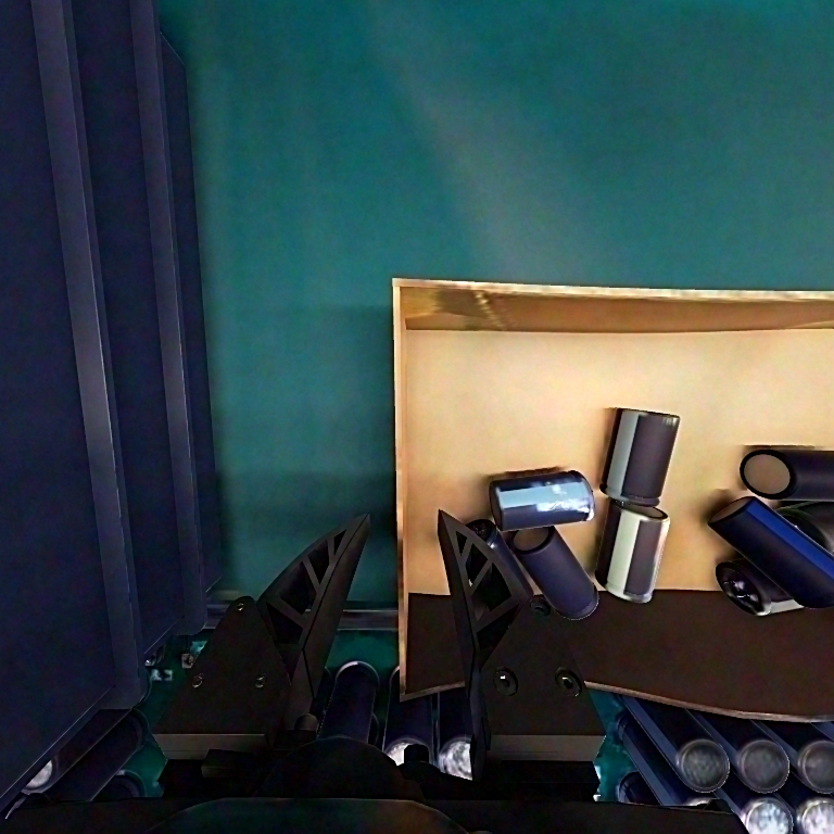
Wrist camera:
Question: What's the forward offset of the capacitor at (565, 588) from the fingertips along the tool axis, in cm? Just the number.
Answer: 2

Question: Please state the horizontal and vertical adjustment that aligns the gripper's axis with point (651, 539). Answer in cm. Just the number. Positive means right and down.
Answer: (16, 4)

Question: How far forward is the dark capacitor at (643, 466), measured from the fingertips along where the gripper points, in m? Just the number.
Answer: 0.04

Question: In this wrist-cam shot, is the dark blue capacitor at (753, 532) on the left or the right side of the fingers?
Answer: right

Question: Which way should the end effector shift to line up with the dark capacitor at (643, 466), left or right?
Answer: right

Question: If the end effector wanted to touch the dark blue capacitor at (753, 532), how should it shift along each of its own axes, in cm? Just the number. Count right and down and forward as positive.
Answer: (23, 4, 3)

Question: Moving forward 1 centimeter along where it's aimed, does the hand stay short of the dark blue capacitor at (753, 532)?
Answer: yes

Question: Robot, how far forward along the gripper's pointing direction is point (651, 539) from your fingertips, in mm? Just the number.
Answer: 30

